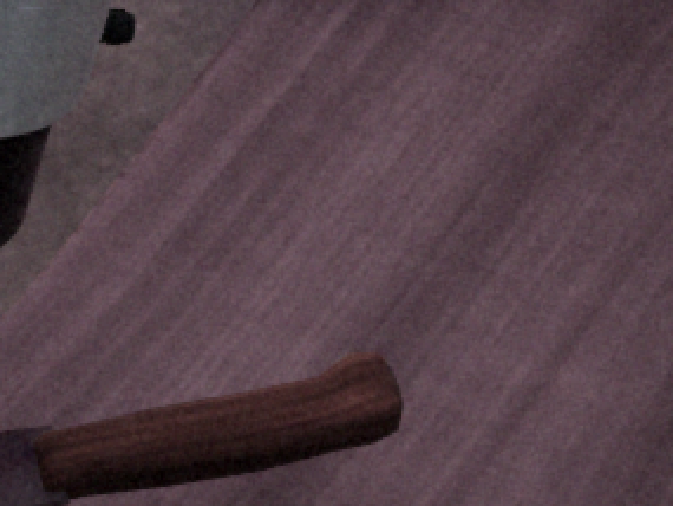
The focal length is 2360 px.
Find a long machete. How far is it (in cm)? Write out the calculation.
Pixel: (27, 459)
Endpoints: (125, 414), (141, 489)
Size in the image = sqrt((141 - 125)^2 + (489 - 414)^2) = 77 px
True size: about 2.4 cm
Depth = focal length * true size / size in the image = 2360 * 2.4 / 77 = 73.6 cm
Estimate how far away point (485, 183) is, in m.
0.88
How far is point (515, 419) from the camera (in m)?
0.80
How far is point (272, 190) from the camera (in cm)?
89.3
